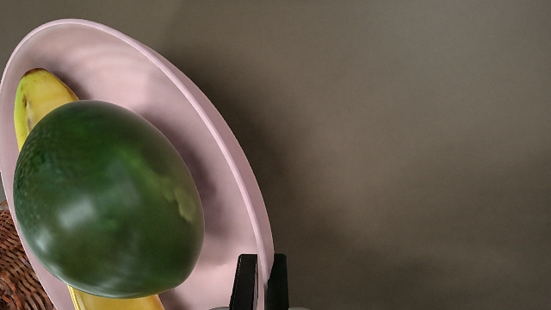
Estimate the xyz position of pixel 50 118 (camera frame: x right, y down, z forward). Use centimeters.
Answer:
(-8.4, -1.4, 13.0)

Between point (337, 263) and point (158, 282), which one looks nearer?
point (158, 282)

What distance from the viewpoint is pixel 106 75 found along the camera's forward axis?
0.179m

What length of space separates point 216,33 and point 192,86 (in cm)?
7.4

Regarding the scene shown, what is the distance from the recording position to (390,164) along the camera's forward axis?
156 millimetres

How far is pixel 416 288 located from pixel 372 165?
0.063m

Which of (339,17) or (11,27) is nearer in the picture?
(339,17)

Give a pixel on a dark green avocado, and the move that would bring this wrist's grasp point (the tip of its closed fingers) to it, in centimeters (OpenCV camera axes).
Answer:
(87, 165), offset (-5.9, -4.7, -2.7)

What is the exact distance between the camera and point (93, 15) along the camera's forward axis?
0.241 metres

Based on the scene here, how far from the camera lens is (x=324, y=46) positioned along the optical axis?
0.520 feet

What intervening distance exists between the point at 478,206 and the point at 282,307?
91 mm

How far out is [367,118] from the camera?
156 mm

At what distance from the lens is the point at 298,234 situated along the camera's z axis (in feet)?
0.640

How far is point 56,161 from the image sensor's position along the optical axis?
11.6 cm

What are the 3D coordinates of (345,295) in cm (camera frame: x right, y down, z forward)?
(3.8, 7.6, 18.9)

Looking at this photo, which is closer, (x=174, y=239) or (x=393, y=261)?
(x=174, y=239)

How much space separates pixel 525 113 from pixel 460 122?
0.021 meters

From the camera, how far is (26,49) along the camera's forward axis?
0.169 meters
